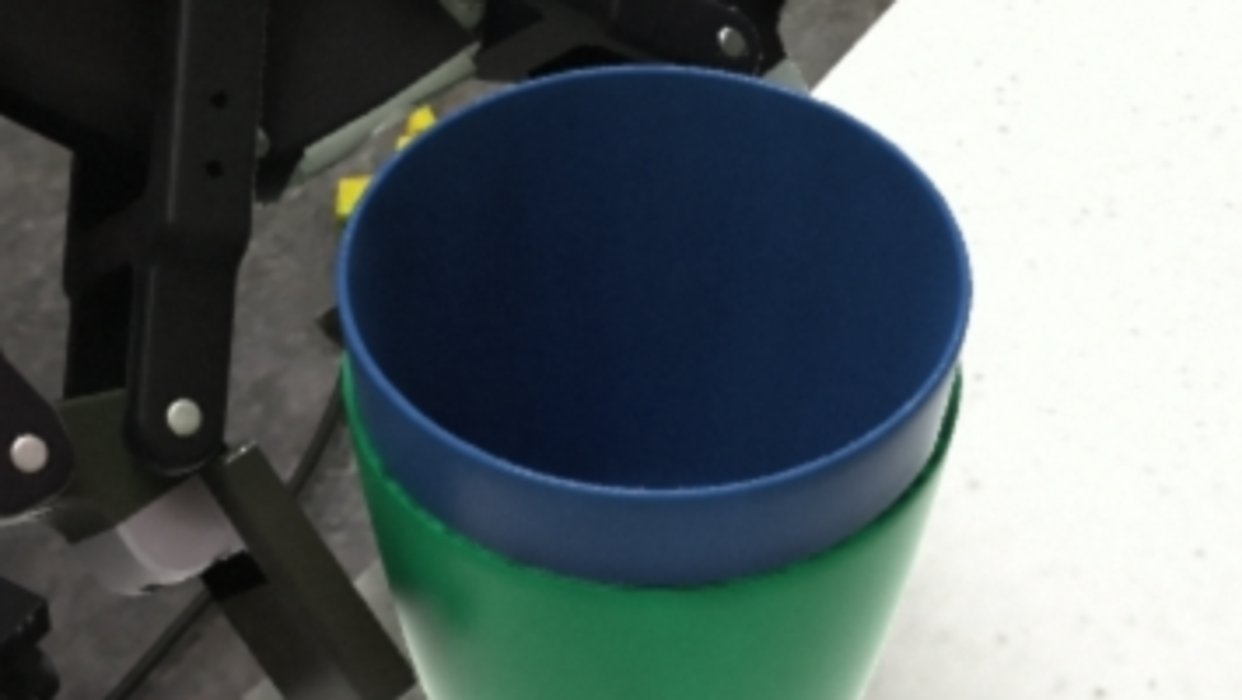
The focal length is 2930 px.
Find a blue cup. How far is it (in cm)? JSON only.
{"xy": [767, 271], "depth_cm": 40.4}
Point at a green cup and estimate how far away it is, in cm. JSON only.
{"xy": [753, 694], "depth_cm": 36.3}
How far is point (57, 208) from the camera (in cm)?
176.6
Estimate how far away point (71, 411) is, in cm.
34.7
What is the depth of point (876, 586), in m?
0.364
